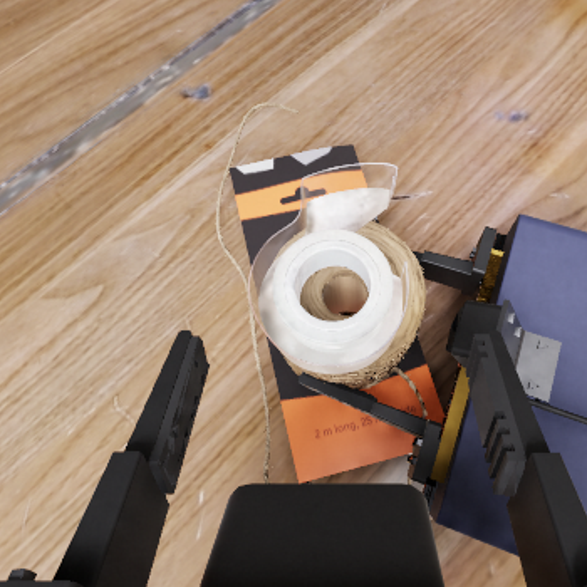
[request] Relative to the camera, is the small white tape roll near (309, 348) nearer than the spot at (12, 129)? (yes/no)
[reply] Yes
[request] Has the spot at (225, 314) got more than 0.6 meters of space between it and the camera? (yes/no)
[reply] No
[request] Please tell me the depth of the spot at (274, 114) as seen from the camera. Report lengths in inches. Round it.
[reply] I'd say 14 inches.
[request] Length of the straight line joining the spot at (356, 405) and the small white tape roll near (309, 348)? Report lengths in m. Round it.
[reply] roughly 0.05 meters
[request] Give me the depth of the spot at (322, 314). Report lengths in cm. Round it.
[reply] 19 centimeters, roughly.
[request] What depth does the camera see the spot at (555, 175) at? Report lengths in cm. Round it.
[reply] Maybe 31 centimeters.
